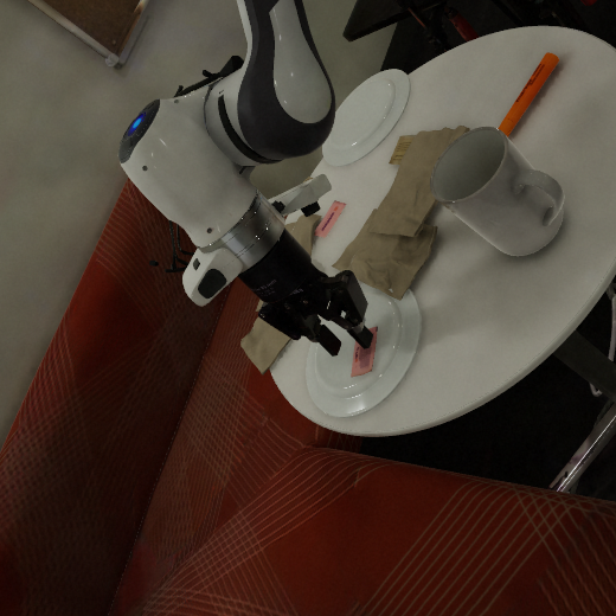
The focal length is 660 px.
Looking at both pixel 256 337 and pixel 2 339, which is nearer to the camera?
pixel 256 337

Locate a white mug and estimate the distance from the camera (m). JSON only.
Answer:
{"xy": [532, 216], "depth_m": 0.667}

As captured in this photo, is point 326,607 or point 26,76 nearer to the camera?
point 326,607

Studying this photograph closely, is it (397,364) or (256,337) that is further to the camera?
(256,337)

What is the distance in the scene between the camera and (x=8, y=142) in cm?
157.9

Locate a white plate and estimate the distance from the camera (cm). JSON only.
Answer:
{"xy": [352, 126], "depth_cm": 107.5}

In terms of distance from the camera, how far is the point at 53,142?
1.649 metres

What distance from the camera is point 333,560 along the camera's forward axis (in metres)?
1.068

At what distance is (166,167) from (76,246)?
1.175m

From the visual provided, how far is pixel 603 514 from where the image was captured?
32.03 inches

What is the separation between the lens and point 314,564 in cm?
109.4

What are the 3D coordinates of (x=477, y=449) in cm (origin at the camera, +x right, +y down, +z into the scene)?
(39.1, 32.5, 154.6)

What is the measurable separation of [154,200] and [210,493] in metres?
0.897

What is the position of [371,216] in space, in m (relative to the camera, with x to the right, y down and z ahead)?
(0.092, -0.133, 0.951)

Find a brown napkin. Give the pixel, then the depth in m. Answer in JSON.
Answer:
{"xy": [389, 260], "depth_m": 0.861}

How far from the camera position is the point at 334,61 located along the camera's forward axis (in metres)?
2.271

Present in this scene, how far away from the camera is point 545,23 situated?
114.8cm

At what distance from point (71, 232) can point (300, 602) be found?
1077mm

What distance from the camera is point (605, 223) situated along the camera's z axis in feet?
2.176

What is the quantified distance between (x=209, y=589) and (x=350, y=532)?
1.181ft
